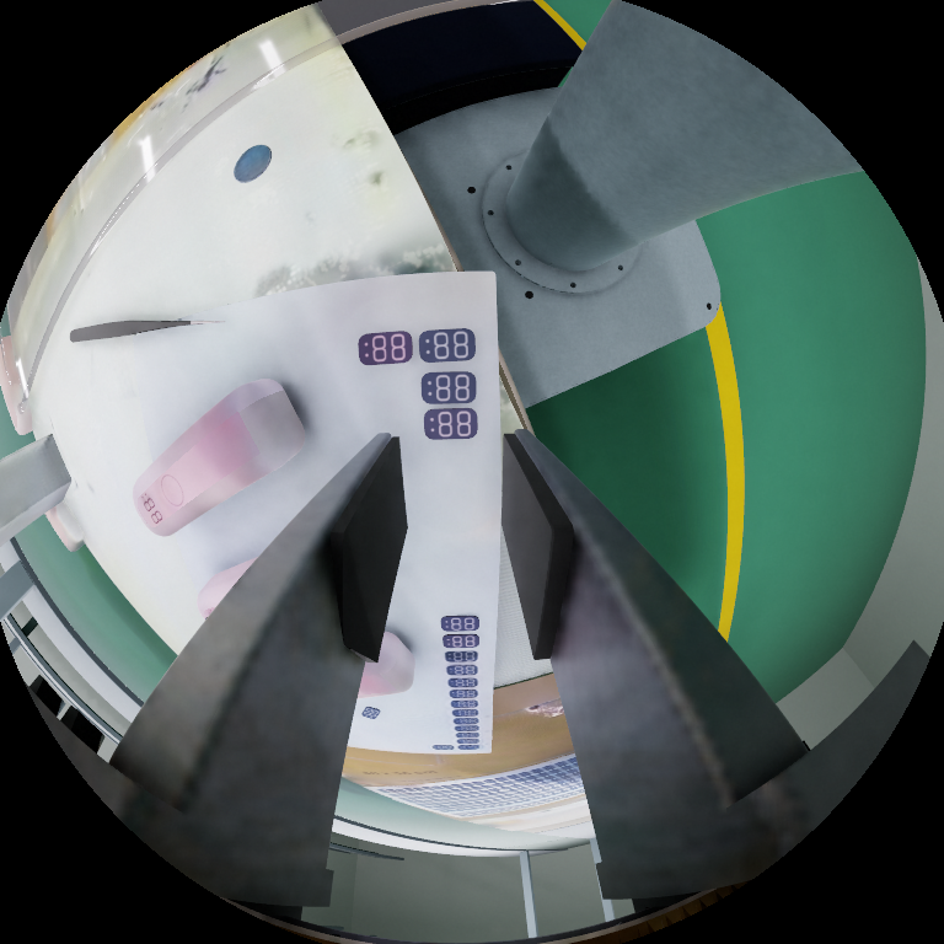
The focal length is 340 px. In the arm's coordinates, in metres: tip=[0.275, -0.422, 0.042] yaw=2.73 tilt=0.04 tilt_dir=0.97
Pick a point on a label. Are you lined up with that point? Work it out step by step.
Label: pixel (465, 392)
Going straight down, the gripper lands at: (454, 453)
Offset right in the picture: about 0.003 m
Offset up in the picture: about 0.022 m
Picture right, in the arm's axes = (cos(yaw), sin(yaw)) = (cos(2.73), sin(2.73)) = (-0.916, 0.400)
Picture up, in the arm's axes = (-sin(yaw), cos(yaw)) = (-0.400, -0.916)
Move = offset right * picture right + offset up * picture up = 0.003 * (-0.916, 0.400) + 0.022 * (-0.400, -0.916) = (-0.012, -0.019) m
New position = tip + move = (0.275, -0.422) + (-0.012, -0.019) = (0.263, -0.441) m
Length of the move = sqrt((-0.012)^2 + (-0.019)^2) = 0.022 m
Lined up (within 0.02 m)? 0.022 >= 0.02, so no
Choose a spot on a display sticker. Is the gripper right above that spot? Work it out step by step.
Display sticker: pixel (375, 346)
Going straight down, the gripper lands at: (454, 453)
Offset right in the picture: about -0.025 m
Offset up in the picture: about 0.038 m
Picture right, in the arm's axes = (cos(yaw), sin(yaw)) = (cos(2.73), sin(2.73)) = (-0.916, 0.400)
Picture up, in the arm's axes = (-sin(yaw), cos(yaw)) = (-0.400, -0.916)
Move = offset right * picture right + offset up * picture up = -0.025 * (-0.916, 0.400) + 0.038 * (-0.400, -0.916) = (0.008, -0.045) m
New position = tip + move = (0.275, -0.422) + (0.008, -0.045) = (0.283, -0.467) m
Length of the move = sqrt(0.008^2 + (-0.045)^2) = 0.046 m
Lined up (within 0.02 m)? 0.046 >= 0.02, so no
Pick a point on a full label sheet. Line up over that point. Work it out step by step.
Full label sheet: pixel (468, 792)
Going straight down, the gripper lands at: (454, 453)
Offset right in the picture: about 0.000 m
Offset up in the picture: about -0.418 m
Picture right, in the arm's axes = (cos(yaw), sin(yaw)) = (cos(2.73), sin(2.73)) = (-0.916, 0.400)
Picture up, in the arm's axes = (-sin(yaw), cos(yaw)) = (-0.400, -0.916)
Move = offset right * picture right + offset up * picture up = 0.000 * (-0.916, 0.400) + (-0.418) * (-0.400, -0.916) = (0.167, 0.383) m
New position = tip + move = (0.275, -0.422) + (0.167, 0.383) = (0.442, -0.039) m
Length of the move = sqrt(0.167^2 + 0.383^2) = 0.418 m
Already lined up (within 0.02 m)? 0.418 >= 0.02, so no
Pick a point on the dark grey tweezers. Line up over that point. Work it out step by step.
Dark grey tweezers: pixel (134, 327)
Going straight down, the gripper lands at: (454, 453)
Offset right in the picture: about -0.135 m
Offset up in the picture: about 0.064 m
Picture right, in the arm's axes = (cos(yaw), sin(yaw)) = (cos(2.73), sin(2.73)) = (-0.916, 0.400)
Picture up, in the arm's axes = (-sin(yaw), cos(yaw)) = (-0.400, -0.916)
Move = offset right * picture right + offset up * picture up = -0.135 * (-0.916, 0.400) + 0.064 * (-0.400, -0.916) = (0.098, -0.113) m
New position = tip + move = (0.275, -0.422) + (0.098, -0.113) = (0.373, -0.535) m
Length of the move = sqrt(0.098^2 + (-0.113)^2) = 0.150 m
Already lined up (within 0.02 m)? 0.150 >= 0.02, so no
